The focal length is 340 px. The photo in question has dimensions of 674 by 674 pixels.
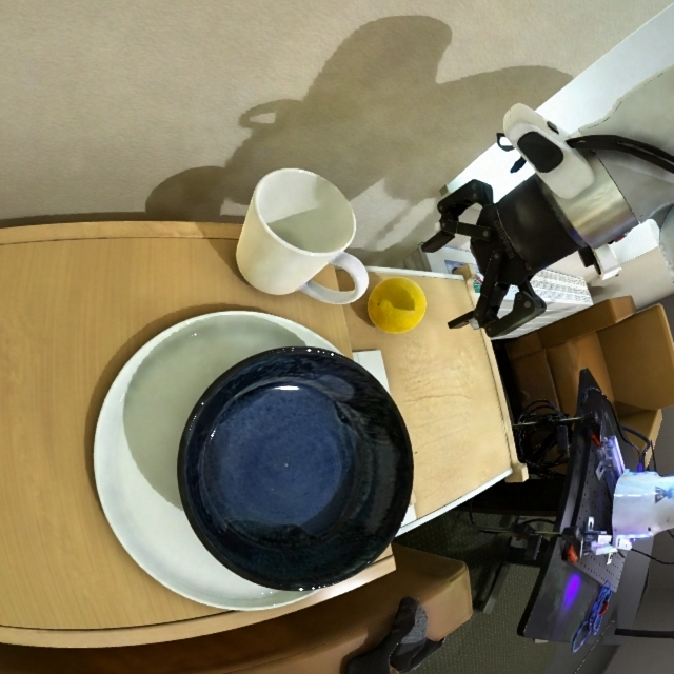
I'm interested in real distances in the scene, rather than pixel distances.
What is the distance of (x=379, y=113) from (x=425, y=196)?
0.211 metres

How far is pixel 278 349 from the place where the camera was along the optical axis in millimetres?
238

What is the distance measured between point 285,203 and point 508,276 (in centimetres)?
21.8

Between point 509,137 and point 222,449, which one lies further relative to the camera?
point 222,449

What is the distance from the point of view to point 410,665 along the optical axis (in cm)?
29.0

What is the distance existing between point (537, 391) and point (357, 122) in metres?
1.530

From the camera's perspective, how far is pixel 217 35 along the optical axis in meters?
0.198

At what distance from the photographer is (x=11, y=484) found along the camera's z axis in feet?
0.538

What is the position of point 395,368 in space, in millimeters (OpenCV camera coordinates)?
(74, 40, 426)

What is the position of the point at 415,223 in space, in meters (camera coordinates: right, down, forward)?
(0.147, -0.212, 0.600)

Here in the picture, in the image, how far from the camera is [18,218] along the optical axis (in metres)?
0.300

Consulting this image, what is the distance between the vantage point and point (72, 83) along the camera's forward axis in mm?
181

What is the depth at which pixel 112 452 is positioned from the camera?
215 mm

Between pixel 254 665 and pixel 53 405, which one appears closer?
pixel 53 405

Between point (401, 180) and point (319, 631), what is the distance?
24.31 inches

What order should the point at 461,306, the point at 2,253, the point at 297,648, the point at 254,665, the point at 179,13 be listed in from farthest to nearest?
the point at 461,306, the point at 297,648, the point at 254,665, the point at 2,253, the point at 179,13

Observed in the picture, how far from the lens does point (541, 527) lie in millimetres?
1492

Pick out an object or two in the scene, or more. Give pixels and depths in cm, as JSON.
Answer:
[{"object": "dark blue bowl", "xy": [305, 477], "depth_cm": 27.5}, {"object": "white mug", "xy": [283, 234], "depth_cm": 34.8}, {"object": "yellow lemon", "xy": [404, 308], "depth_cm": 38.2}]
